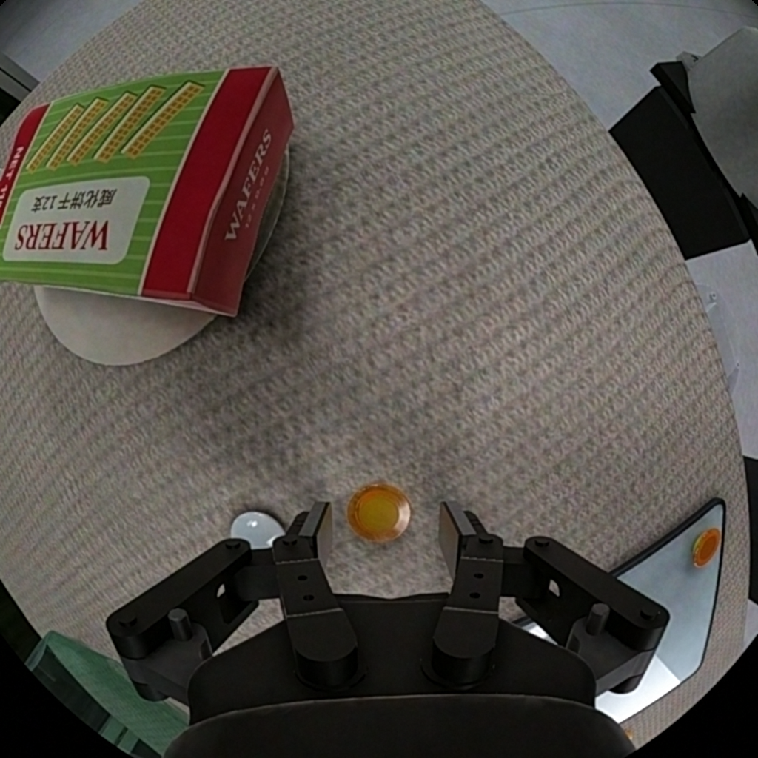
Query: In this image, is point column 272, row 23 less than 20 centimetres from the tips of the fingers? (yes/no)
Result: No.
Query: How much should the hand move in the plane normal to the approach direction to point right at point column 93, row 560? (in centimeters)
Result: Left: 19.4 centimetres, down: 5.9 centimetres.
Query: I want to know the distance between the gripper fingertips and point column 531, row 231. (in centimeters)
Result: 15.7 centimetres.
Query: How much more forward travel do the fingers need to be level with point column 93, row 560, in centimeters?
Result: 1.7 centimetres.
